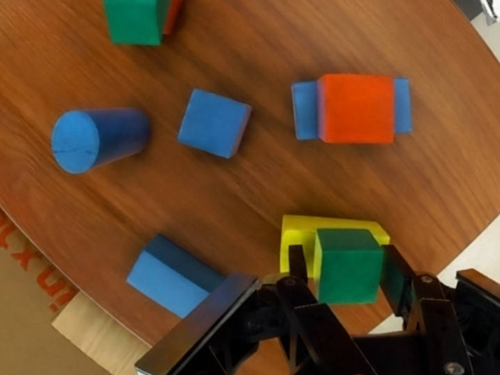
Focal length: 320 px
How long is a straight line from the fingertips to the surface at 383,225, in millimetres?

around 52 mm

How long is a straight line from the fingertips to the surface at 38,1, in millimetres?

around 276 mm

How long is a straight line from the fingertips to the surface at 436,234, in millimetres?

around 84 mm

